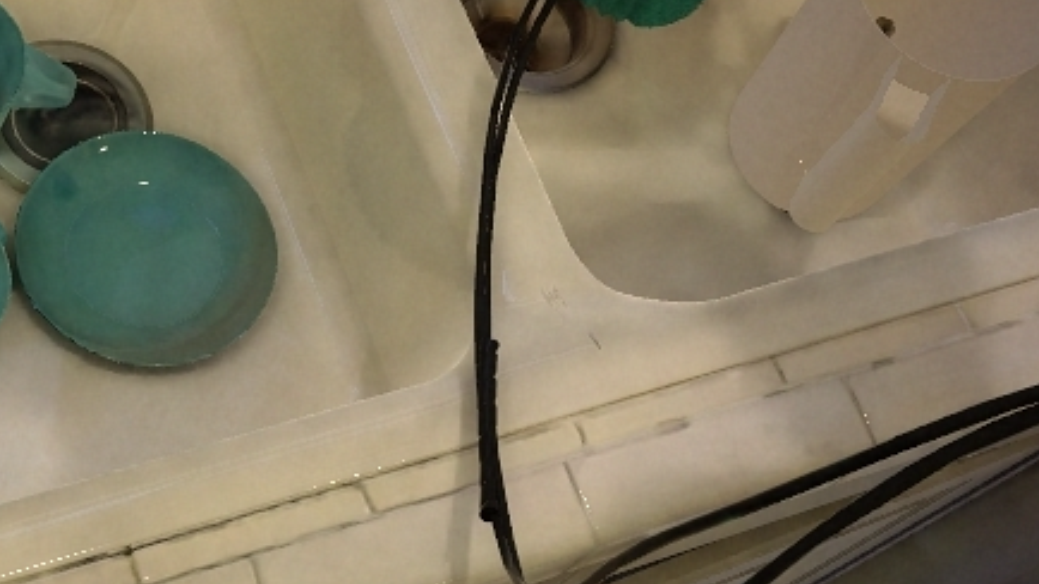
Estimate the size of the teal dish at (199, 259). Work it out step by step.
True size ≈ 15.1 cm
Edge pixels: (14, 247), (277, 247)
Size in pixels = 277 - 14 = 263 px
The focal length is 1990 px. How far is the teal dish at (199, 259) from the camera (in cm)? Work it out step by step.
Depth = focal length · true size / size in pixels = 1990 · 15.1 / 263 = 114.3 cm
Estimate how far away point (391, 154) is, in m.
1.050
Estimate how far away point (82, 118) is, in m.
1.173
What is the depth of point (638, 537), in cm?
93.1
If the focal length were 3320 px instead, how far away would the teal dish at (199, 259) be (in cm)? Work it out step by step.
Depth = focal length · true size / size in pixels = 3320 · 15.1 / 263 = 190.6 cm
